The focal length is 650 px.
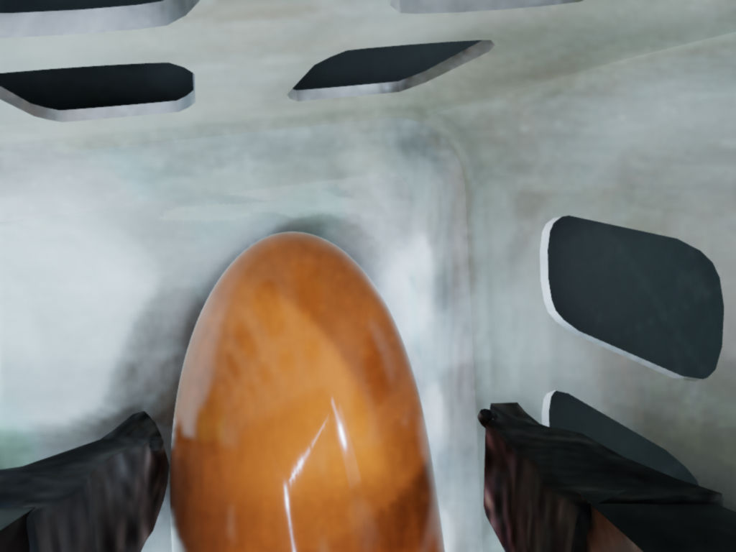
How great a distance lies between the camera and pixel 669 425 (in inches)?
2.91

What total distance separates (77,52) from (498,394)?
3.28 inches

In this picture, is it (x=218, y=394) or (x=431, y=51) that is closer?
(x=218, y=394)

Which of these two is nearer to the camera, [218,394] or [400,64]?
[218,394]

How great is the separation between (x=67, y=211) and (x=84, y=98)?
1.6cm

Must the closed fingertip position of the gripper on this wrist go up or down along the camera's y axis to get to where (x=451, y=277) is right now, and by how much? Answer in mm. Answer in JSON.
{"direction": "up", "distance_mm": 21}

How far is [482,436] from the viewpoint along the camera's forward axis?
11.2 cm

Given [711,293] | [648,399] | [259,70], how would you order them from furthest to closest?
1. [711,293]
2. [648,399]
3. [259,70]

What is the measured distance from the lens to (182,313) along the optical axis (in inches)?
3.76

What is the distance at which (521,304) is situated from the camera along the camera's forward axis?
0.312ft

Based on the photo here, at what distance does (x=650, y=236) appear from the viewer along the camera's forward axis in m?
0.12

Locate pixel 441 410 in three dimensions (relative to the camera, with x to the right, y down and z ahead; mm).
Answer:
(13, 23, 112)

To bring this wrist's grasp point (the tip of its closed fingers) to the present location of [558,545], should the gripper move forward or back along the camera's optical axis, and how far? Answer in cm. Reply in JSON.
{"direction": "back", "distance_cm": 2.8}

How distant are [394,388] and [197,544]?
28mm

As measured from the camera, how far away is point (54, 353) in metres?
0.09

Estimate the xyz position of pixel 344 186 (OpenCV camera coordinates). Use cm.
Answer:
(-0.4, -1.3, 9.8)

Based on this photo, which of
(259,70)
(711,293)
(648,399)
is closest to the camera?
(259,70)

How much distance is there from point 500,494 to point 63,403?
0.06m

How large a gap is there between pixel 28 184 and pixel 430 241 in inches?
2.28

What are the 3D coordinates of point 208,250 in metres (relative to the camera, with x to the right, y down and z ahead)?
(-0.023, -0.004, 0.094)

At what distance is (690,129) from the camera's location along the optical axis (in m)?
0.06

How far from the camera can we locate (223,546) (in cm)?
7.1

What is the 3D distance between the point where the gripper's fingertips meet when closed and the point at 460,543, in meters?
0.05

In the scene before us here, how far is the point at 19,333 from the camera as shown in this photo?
0.09 meters

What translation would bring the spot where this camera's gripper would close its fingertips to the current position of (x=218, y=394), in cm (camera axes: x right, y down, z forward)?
(-1.1, -0.8, -1.7)

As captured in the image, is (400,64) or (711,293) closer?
(400,64)

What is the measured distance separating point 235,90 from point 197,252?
0.04 metres
